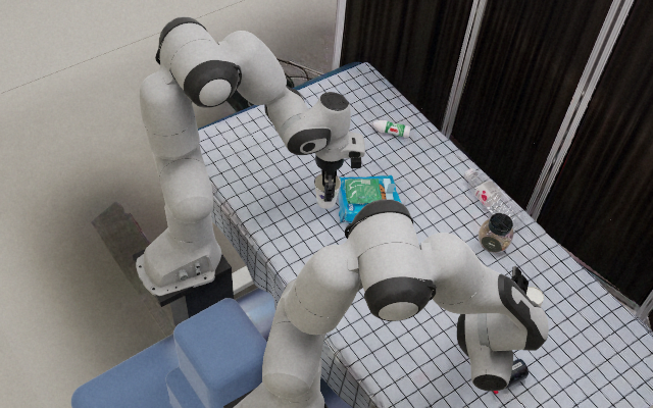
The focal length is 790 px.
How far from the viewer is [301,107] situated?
6.265ft

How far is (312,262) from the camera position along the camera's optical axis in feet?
4.454

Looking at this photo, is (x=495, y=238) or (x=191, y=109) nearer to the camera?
(x=191, y=109)

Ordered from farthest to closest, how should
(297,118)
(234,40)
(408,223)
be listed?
(297,118), (234,40), (408,223)

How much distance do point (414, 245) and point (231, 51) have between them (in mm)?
578

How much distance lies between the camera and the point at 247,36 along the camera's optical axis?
63.55 inches

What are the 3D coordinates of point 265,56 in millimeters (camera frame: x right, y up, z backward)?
(-126, 307, -1636)

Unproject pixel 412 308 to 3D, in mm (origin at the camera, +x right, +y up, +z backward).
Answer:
(142, -172, -1291)

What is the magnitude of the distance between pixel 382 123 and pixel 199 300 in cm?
77.6

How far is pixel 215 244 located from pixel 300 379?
65.1cm

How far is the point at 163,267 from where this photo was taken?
1979mm

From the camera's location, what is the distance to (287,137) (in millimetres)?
1880

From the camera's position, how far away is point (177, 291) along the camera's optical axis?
6.610 feet

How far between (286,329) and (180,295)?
572 millimetres

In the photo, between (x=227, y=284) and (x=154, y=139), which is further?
(x=227, y=284)

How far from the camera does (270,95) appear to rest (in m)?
1.697

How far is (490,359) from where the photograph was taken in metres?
1.609
